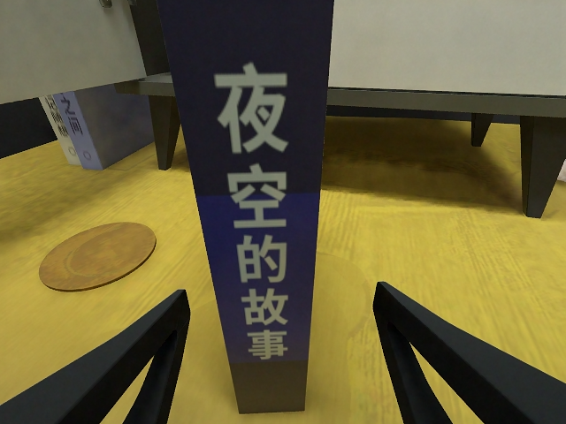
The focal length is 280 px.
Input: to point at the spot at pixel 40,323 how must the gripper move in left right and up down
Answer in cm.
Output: left by 18.1cm and down by 9.2cm
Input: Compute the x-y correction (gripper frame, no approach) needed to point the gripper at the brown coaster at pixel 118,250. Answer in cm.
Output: left by 15.9cm and down by 8.2cm
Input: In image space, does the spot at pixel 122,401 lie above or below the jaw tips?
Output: below
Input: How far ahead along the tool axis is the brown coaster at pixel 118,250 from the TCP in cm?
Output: roughly 15.0cm
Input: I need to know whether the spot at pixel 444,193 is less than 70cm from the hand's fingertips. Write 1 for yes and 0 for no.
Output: 1
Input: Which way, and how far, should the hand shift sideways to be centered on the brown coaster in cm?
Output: left by 15.9cm
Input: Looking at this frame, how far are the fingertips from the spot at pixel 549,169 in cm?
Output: roughly 35.2cm
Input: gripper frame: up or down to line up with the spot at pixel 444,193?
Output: down
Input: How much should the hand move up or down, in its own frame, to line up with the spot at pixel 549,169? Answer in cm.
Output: down by 1.8cm
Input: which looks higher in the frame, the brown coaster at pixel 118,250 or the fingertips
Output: the brown coaster at pixel 118,250
